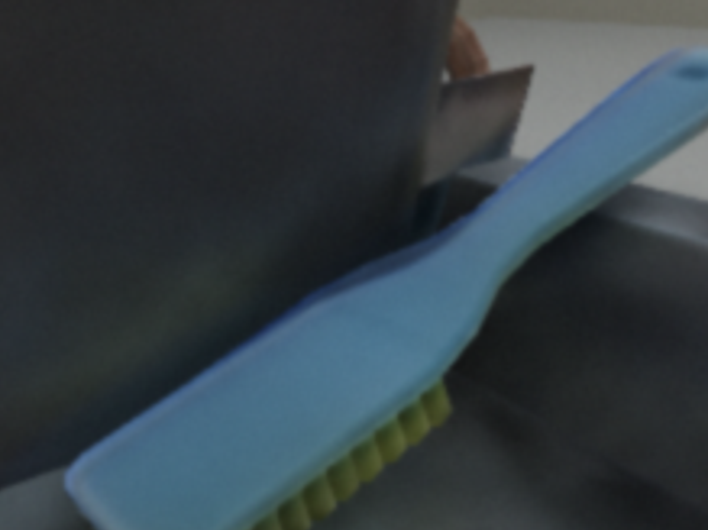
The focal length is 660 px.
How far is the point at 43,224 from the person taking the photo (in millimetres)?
152

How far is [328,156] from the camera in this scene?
0.700 ft

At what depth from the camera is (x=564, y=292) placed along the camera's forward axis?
23.6 cm

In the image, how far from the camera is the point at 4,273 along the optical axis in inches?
5.82

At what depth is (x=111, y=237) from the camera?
168 mm

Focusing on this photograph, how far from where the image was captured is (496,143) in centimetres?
27.0

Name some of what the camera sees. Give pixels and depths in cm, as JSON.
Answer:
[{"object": "blue brush", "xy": [324, 386], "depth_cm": 17.1}]

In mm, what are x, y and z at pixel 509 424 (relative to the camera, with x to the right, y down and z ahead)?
(43, 52, 238)

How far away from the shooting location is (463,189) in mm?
255

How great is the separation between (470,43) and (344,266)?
0.10 metres

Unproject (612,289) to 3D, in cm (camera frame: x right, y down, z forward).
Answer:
(6.3, 1.0, 22.7)

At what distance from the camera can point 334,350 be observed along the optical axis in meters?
0.18
